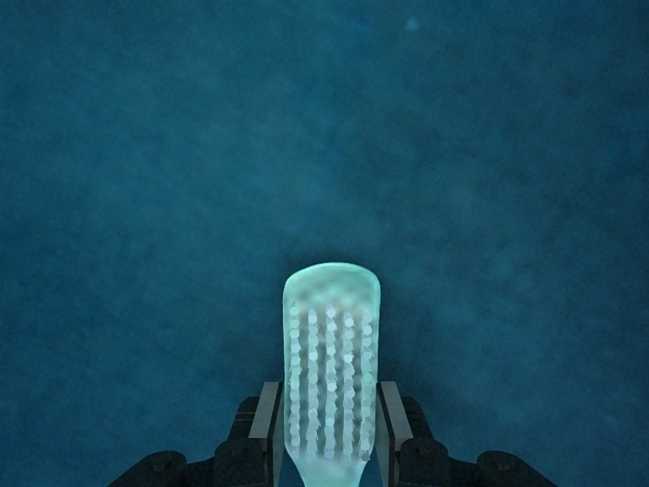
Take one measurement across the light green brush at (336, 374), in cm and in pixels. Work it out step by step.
Physical size ≈ 3.1 cm
Endpoints: (284, 374), (376, 374)
Size in pixels = 376 - 284 = 92 px
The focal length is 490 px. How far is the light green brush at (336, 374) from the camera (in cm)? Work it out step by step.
Distance from the camera = focal length * physical size / size in pixels = 490 * 3.1 / 92 = 16.5 cm
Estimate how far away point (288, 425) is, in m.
0.17
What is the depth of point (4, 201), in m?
0.19
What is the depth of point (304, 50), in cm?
17.8
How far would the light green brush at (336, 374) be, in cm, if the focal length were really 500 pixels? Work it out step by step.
Distance from the camera = focal length * physical size / size in pixels = 500 * 3.1 / 92 = 16.8 cm
